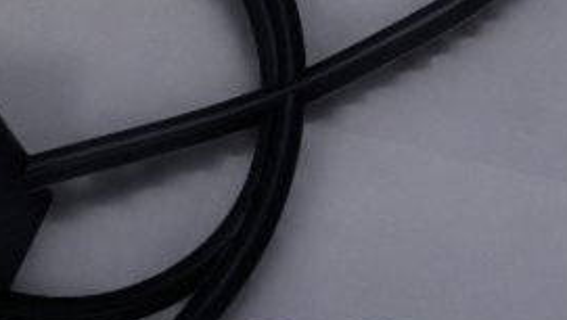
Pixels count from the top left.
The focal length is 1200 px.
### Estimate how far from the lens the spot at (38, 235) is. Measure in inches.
~9.7 in

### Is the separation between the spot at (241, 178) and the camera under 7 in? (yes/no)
No

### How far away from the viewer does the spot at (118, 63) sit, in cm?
~26.2 cm

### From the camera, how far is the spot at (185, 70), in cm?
~25.8 cm

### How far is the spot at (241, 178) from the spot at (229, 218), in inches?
~0.5 in

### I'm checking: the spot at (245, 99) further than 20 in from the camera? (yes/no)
No

